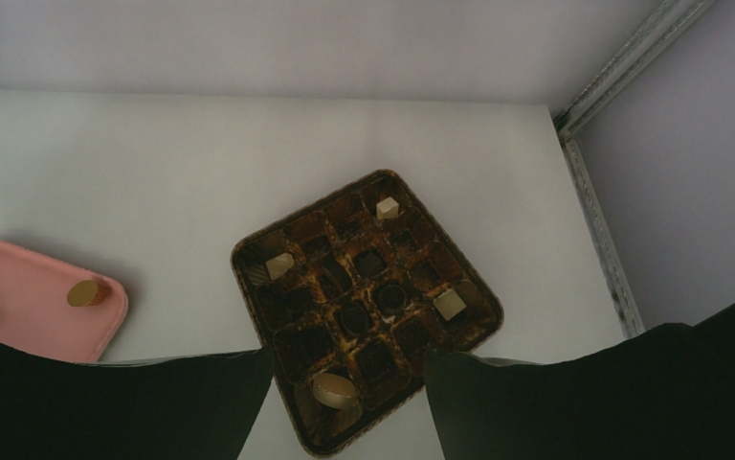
depth at the round brown chocolate seen at (93, 288): 240 millimeters
the spot at (299, 322) depth from viewpoint: 206 millimeters
lens-to-white oval chocolate seen at (328, 383) distance: 205 millimeters
direct distance the spot at (635, 301)–the white oval chocolate seen at (328, 383): 385 millimeters
